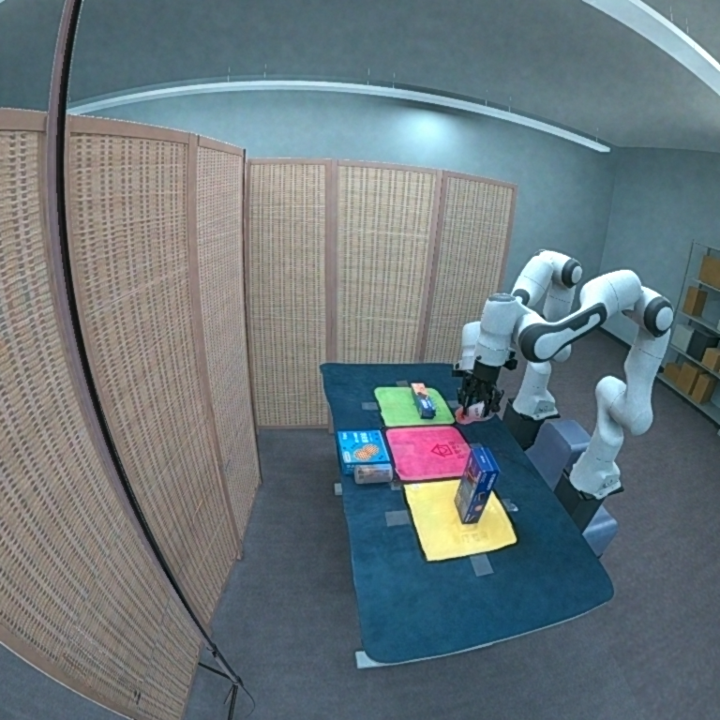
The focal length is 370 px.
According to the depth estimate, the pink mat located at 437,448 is 1.30 metres from the camera.
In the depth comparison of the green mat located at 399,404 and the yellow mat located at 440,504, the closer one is the yellow mat.
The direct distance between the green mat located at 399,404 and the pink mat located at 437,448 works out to 0.31 metres.
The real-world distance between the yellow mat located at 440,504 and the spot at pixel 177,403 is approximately 0.83 metres.
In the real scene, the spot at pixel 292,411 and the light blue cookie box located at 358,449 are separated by 1.26 metres, point to point.
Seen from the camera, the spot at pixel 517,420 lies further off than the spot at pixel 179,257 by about 0.65 metres.
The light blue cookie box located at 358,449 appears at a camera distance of 1.20 metres.
